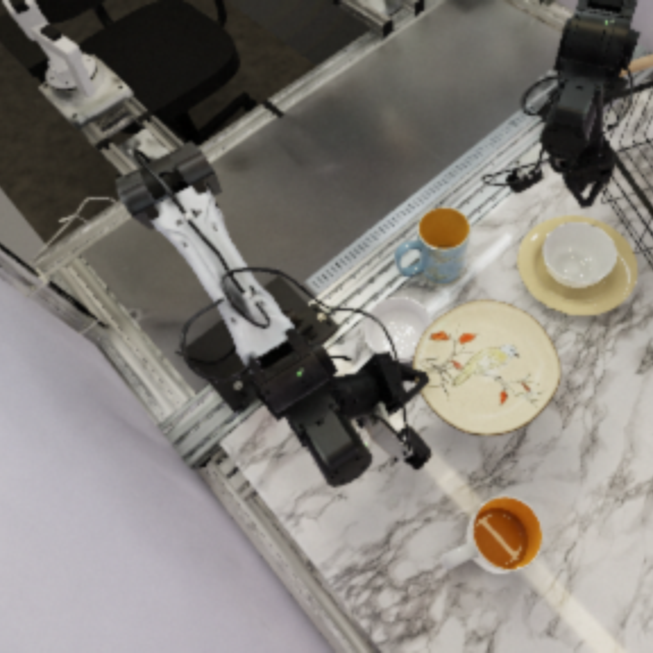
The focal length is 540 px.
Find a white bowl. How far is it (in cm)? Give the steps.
Pixel: (586, 261)
Edge pixels: (544, 255), (616, 255)
Size in pixels = 616 - 544 = 72 px
Physical size ~ 11.4 cm
Depth = focal length * physical size / size in pixels = 540 * 11.4 / 72 = 85.5 cm
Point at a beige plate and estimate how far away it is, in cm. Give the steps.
Pixel: (506, 357)
Edge pixels: (437, 318), (536, 416)
Size in pixels = sqrt((536 - 437)**2 + (416 - 318)**2) = 139 px
Physical size ~ 19.3 cm
Depth = focal length * physical size / size in pixels = 540 * 19.3 / 139 = 75.0 cm
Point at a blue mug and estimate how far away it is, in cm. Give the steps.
Pixel: (441, 261)
Edge pixels: (428, 280), (437, 206)
Size in pixels = sqrt((437 - 428)**2 + (280 - 206)**2) = 75 px
Physical size ~ 12.7 cm
Depth = focal length * physical size / size in pixels = 540 * 12.7 / 75 = 91.4 cm
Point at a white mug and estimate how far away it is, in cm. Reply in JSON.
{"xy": [499, 540], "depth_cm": 75.3}
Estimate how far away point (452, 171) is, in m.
1.058
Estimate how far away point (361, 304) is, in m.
0.942
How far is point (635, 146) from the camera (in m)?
1.022
